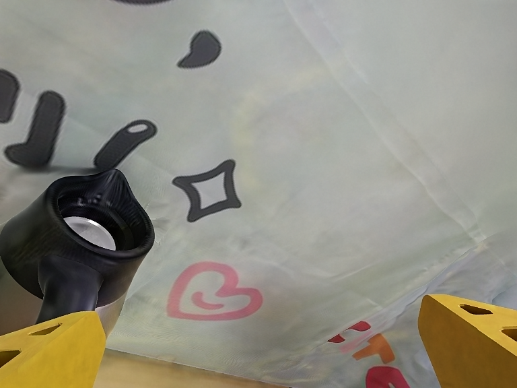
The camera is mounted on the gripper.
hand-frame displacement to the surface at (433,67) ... 0.154 m to the right; 0.050 m up; 0.226 m forward
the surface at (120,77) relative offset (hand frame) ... 0.090 m to the left; 0.049 m up; 0.163 m forward
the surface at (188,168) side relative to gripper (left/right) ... left
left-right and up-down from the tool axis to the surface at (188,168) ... 0.057 m to the left; 0.028 m down
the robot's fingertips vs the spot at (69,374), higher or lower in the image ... higher
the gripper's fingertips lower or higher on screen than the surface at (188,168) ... lower
